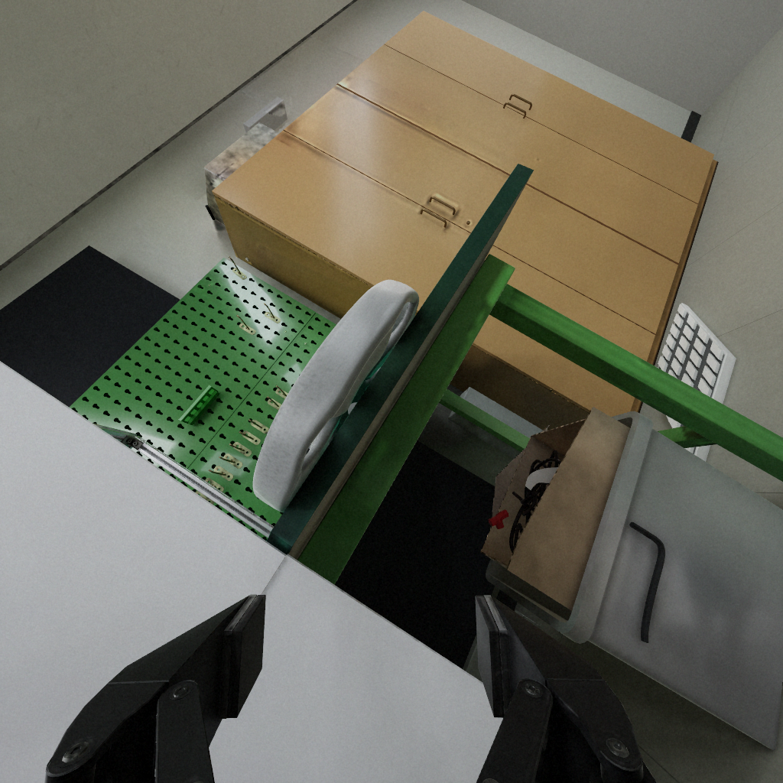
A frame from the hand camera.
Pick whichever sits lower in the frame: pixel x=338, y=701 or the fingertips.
Pixel x=338, y=701
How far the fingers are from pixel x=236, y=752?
24.5 cm
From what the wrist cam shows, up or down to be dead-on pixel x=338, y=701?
Down
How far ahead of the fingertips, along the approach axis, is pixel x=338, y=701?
14.3 cm
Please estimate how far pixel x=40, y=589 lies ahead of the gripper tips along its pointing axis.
13.4 cm
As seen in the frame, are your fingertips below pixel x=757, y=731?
No
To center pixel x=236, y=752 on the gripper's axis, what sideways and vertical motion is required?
11.1 cm left and 17.6 cm down
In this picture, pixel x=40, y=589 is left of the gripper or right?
Left
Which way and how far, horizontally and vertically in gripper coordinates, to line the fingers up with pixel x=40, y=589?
28.2 cm left and 6.1 cm down
